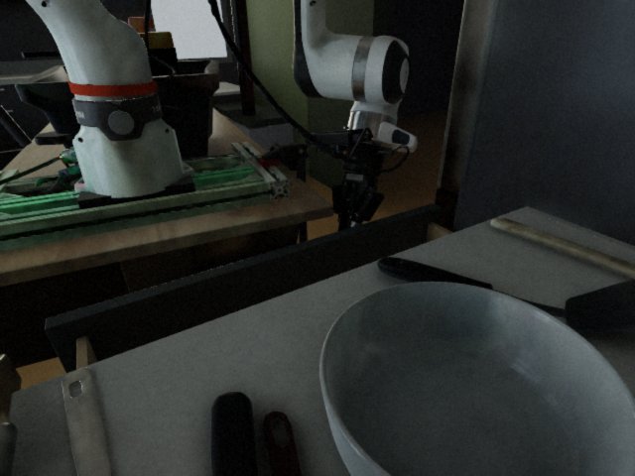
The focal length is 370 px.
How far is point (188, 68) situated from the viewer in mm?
1052

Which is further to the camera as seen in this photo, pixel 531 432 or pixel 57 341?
pixel 57 341

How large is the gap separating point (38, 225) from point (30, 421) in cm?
34.7

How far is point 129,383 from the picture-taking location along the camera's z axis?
30.3 cm

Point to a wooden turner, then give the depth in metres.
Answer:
(518, 228), 0.502 metres

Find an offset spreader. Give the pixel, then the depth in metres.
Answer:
(227, 422), 0.251 metres

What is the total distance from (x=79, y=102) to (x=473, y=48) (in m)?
0.616

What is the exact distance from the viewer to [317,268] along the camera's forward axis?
62.3cm

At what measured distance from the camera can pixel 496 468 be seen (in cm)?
23.2

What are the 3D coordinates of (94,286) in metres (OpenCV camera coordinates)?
(-0.341, 0.074, 0.564)

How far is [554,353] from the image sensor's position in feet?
0.864

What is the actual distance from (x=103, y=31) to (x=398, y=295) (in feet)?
1.639

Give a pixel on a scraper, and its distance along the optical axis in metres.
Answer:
(289, 457), 0.240 metres

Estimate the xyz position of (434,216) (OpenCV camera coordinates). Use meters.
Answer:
(0.229, -0.042, 0.726)

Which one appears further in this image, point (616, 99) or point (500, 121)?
point (500, 121)

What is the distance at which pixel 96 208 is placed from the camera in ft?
1.819

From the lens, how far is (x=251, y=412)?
264 millimetres

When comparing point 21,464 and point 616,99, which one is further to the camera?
point 616,99

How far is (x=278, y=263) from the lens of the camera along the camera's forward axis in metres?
0.577

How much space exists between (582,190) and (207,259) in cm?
57.4

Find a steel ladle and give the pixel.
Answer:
[86, 432]
